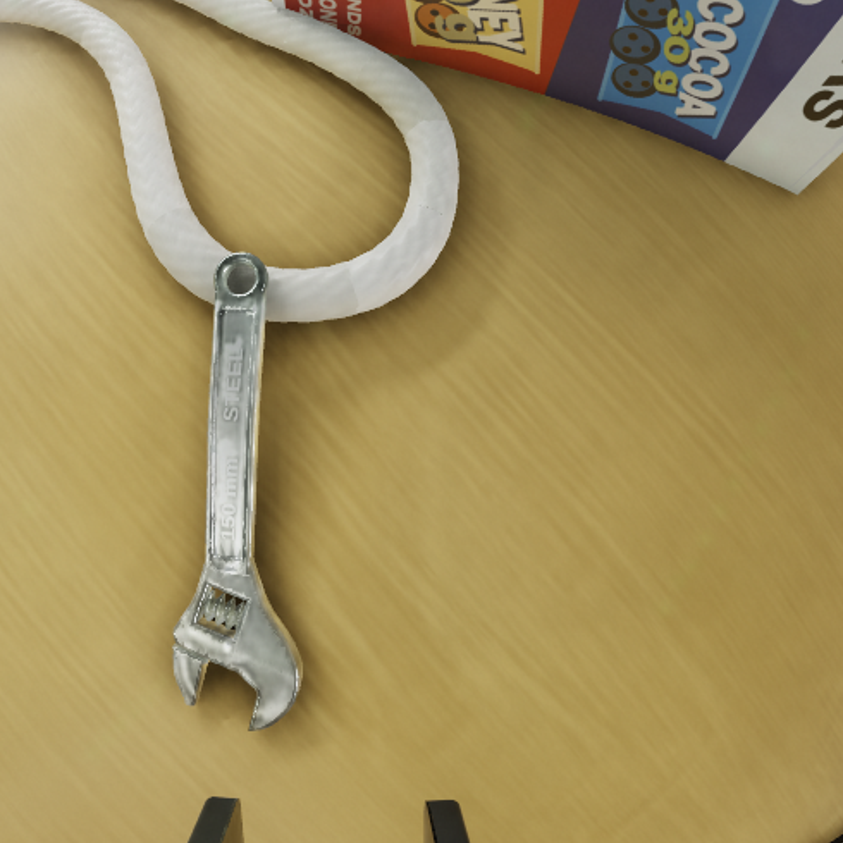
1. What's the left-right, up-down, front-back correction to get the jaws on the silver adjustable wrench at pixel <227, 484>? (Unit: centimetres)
3.4cm left; 6.9cm up; 7.4cm forward
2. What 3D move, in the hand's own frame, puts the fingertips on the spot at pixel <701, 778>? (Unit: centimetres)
12.8cm right; 4.3cm down; 7.1cm forward
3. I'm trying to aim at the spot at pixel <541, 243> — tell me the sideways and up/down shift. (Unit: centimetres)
7.0cm right; 15.1cm up
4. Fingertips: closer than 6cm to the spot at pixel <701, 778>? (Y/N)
N
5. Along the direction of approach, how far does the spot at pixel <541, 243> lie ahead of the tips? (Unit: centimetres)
10.1cm
